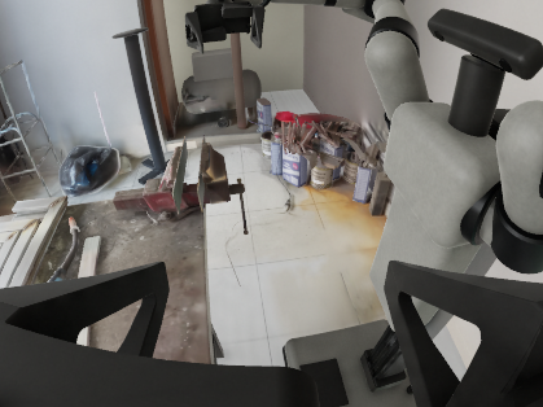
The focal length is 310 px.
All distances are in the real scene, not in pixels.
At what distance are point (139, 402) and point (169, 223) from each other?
661 millimetres

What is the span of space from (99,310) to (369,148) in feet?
6.724

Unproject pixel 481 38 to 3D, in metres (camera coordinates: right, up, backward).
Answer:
(0.224, 0.173, -0.237)

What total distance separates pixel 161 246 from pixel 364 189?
1.641 m

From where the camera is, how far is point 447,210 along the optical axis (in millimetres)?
311

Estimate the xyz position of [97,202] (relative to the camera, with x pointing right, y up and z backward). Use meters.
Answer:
(-0.458, -0.001, -0.718)

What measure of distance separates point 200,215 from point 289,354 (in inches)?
30.04

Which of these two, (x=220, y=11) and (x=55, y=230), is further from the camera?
(x=55, y=230)

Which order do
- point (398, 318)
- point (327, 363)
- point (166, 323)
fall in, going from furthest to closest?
point (327, 363)
point (166, 323)
point (398, 318)

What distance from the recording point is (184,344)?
444mm

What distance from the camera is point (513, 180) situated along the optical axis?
202 millimetres

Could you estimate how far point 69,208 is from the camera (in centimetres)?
70.5

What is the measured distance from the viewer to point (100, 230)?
0.642 m

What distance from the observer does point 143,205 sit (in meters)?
0.657

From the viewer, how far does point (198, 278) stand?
545 mm

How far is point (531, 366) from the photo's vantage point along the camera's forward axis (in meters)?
0.043

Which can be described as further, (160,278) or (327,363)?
(327,363)

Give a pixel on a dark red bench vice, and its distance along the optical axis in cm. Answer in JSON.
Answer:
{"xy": [170, 192], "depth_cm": 63.3}
